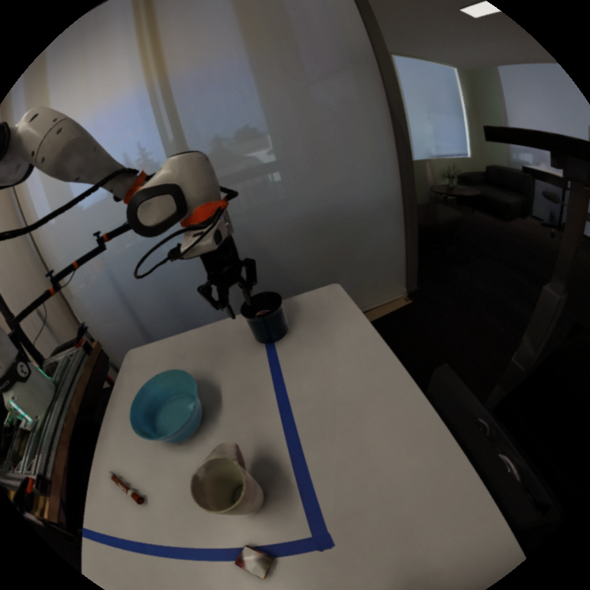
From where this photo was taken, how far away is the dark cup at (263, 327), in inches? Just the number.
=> 22
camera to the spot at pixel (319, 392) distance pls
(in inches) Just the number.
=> 17
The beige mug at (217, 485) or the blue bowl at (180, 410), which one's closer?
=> beige mug
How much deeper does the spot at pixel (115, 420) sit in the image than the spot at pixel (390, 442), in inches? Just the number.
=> 5
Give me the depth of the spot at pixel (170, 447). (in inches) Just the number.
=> 15
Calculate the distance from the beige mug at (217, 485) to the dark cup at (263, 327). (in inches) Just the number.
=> 14
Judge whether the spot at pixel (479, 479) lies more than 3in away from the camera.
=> Yep.
